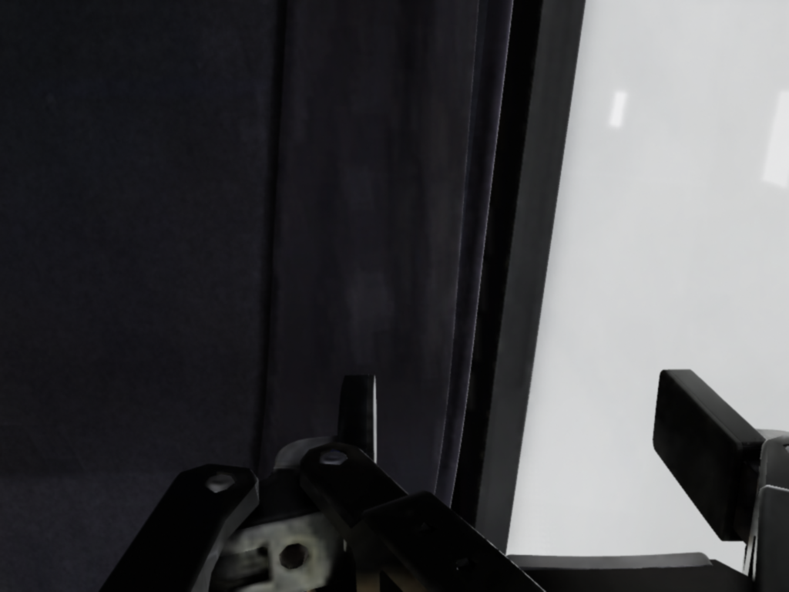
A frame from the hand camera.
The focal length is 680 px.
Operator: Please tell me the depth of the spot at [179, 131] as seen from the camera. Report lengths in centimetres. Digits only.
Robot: 19.9
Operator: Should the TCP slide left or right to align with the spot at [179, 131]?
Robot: left
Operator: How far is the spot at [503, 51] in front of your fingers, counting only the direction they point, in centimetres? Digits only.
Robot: 4.1
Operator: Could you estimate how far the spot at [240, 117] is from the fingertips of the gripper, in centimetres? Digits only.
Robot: 10.9
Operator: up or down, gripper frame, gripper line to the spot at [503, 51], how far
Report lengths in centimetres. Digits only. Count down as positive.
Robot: -8.5
